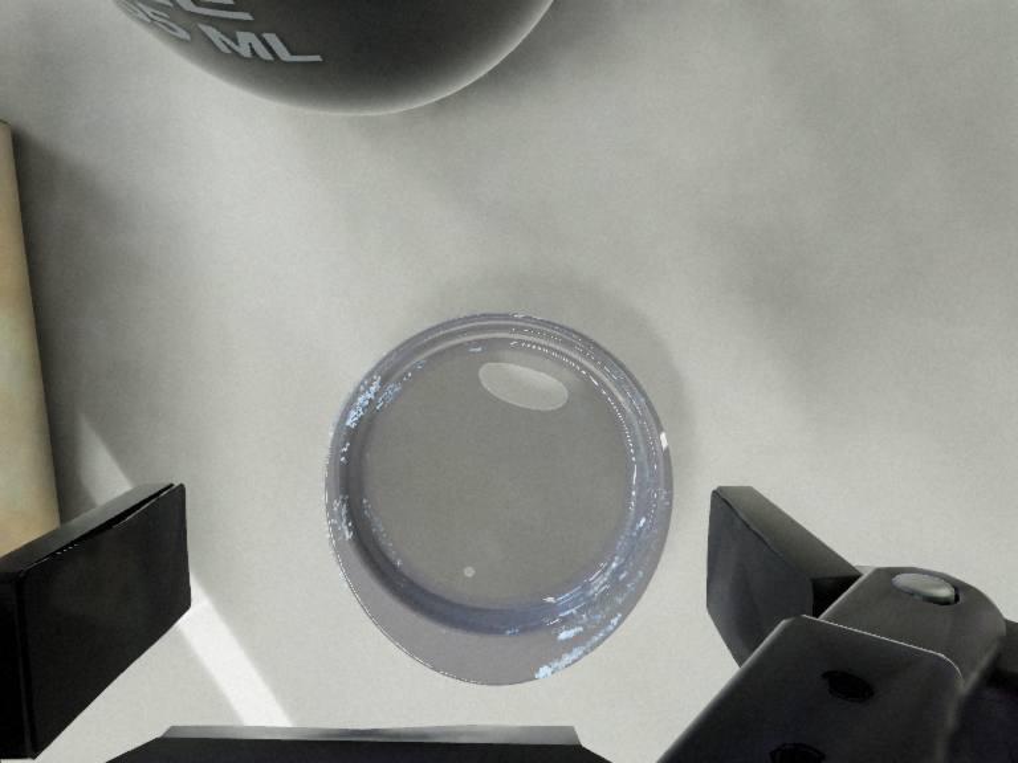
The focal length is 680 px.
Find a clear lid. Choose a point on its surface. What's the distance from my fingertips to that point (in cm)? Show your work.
Where the fingertips would meet: pixel (453, 519), depth ~ 12.4 cm
Clear lid: pixel (398, 441), depth ~ 15.3 cm
Forward = object depth - fingertip depth = 15.3 - 12.4 = 2.9 cm
Right of the fingertips ~ -1.5 cm
Down from the fingertips ~ -1.2 cm
Straight-line distance = sqrt(forward**2 + right**2 + down**2) = sqrt(2.9**2 + (-1.5)**2 + (-1.2)**2) = 3.5 cm
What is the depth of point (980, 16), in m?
0.148
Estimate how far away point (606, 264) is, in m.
0.156
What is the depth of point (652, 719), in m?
0.170
